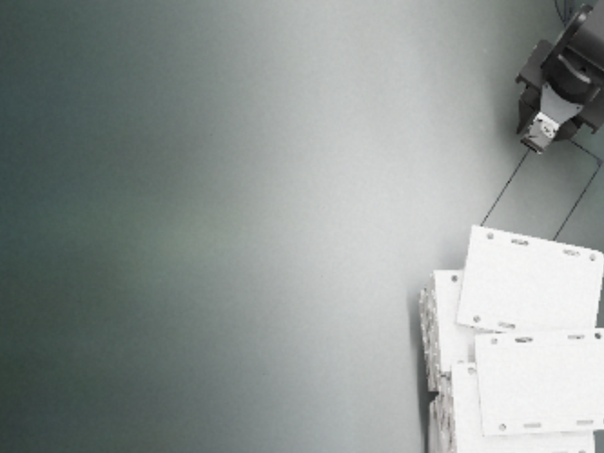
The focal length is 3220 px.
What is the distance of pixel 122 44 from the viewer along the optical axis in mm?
3387

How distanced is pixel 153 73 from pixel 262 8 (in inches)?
5.47

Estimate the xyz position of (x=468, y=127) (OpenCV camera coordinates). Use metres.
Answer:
(0.178, -0.105, 3.431)

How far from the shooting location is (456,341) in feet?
10.843

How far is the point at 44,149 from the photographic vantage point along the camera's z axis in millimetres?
3348

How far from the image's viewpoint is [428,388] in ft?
11.028

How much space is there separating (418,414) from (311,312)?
0.505ft

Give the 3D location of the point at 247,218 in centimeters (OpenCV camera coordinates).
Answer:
(-5.7, -0.9, 336.9)

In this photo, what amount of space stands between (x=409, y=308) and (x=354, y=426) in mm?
140

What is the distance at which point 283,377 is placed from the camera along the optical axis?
3338 millimetres

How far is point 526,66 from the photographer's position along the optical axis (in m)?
3.349

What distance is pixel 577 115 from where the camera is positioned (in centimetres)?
334.0

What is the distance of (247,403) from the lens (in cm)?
332.6

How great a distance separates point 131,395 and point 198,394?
0.070 meters

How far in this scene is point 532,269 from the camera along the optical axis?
10.903ft

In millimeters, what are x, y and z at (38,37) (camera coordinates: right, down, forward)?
(-275, -198, 3374)
